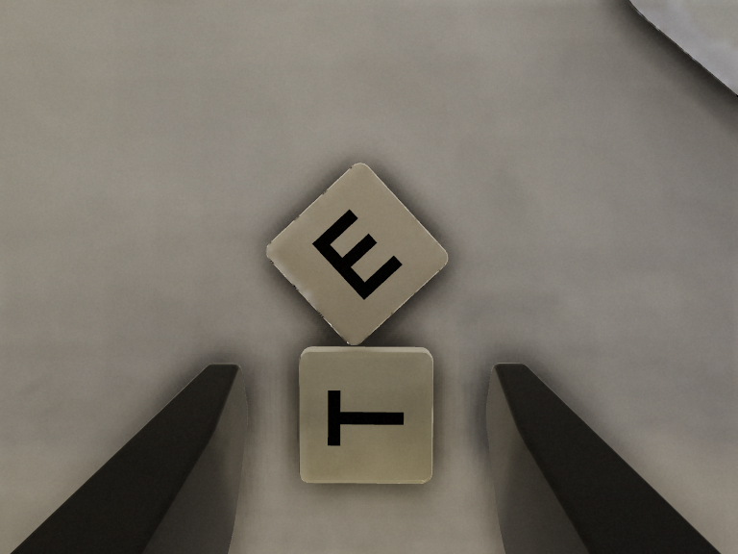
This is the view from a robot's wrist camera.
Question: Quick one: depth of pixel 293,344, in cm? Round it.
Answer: approximately 9 cm

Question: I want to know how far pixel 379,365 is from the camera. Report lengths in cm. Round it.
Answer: approximately 9 cm

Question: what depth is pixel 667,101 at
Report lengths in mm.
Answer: approximately 91 mm

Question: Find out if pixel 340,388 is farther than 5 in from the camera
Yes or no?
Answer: no

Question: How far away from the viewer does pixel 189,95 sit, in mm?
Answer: approximately 91 mm

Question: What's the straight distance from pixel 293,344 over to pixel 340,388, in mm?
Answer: approximately 10 mm

